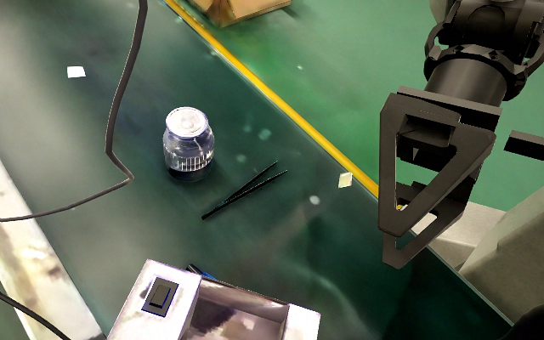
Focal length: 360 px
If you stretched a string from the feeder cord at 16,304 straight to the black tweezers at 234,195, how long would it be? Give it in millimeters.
It comes to 251 millimeters.
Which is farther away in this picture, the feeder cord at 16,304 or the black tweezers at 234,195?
Farther: the black tweezers
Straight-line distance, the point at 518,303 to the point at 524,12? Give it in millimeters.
approx 534 millimeters
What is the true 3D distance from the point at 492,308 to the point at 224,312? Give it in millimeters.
Somewhere around 338 millimeters.
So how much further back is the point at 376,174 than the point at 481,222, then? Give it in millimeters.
The point at 376,174 is 639 millimeters farther back.
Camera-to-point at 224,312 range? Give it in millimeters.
It's about 268 millimeters away.
